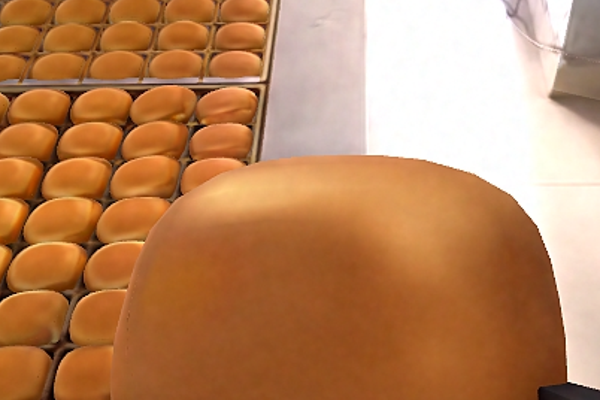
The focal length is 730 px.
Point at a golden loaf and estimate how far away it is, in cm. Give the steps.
Location: (255, 11)
Endpoints: (219, 8), (268, 8)
Span in pixels = 268 - 219 = 49 px
True span ~ 5.9 cm
Distance = focal length * true span / span in pixels = 730 * 5.9 / 49 = 87.9 cm
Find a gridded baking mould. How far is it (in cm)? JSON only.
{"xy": [55, 355], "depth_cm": 57.7}
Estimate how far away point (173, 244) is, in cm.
9.3
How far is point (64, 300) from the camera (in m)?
0.61
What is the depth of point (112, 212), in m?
0.66
